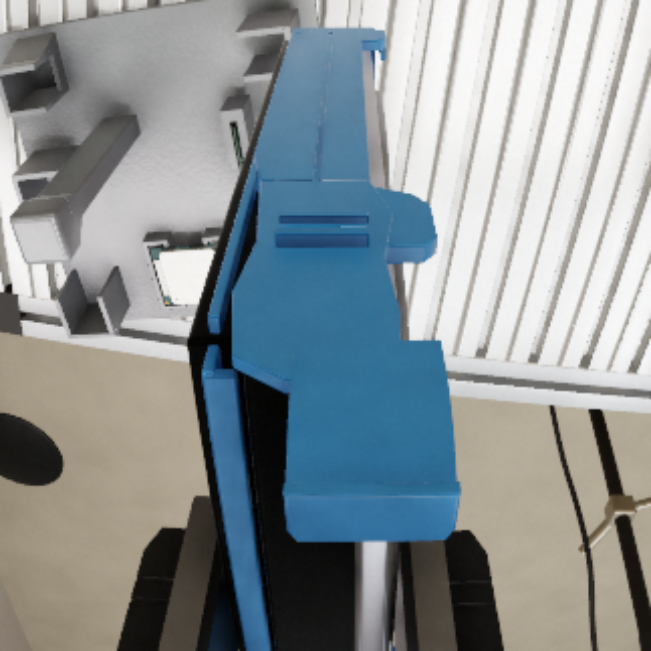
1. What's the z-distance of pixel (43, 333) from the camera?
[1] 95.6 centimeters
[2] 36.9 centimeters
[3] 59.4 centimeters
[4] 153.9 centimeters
[3] 59.4 centimeters
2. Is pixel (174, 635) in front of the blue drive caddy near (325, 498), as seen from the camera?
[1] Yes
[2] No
[2] No
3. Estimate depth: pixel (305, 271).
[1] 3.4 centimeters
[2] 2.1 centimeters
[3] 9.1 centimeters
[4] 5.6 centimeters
[3] 9.1 centimeters
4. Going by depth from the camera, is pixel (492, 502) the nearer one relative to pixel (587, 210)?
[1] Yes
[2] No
[2] No
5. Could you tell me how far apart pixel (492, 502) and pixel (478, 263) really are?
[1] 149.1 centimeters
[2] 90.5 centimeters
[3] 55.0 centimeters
[1] 149.1 centimeters
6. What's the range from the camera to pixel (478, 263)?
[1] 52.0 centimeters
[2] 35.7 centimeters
[1] 52.0 centimeters
